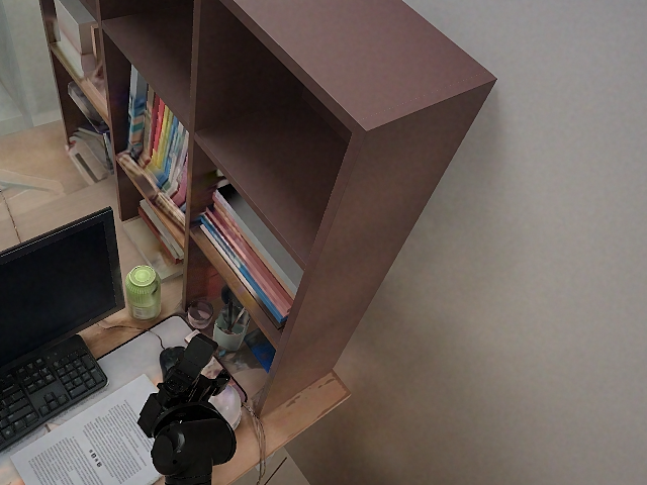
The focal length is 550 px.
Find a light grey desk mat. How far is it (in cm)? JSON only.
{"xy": [125, 355], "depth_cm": 130.0}
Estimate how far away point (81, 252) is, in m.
1.064
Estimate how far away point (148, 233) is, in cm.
149.4
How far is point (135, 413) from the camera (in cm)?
121.6
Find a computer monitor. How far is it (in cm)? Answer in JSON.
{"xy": [39, 274], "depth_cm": 102.7}
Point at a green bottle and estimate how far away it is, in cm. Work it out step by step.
Pixel: (141, 309)
Edges: (126, 296), (160, 296)
Apparent size = 160 − 126 = 34 px
Actual size ≈ 7.7 cm
Distance = focal length × actual size / apparent size = 550 × 7.7 / 34 = 124.6 cm
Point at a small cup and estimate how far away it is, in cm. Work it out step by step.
Pixel: (201, 309)
Edges: (200, 299), (200, 329)
Apparent size = 329 − 299 = 30 px
Actual size ≈ 7.5 cm
Distance = focal length × actual size / apparent size = 550 × 7.5 / 30 = 137.5 cm
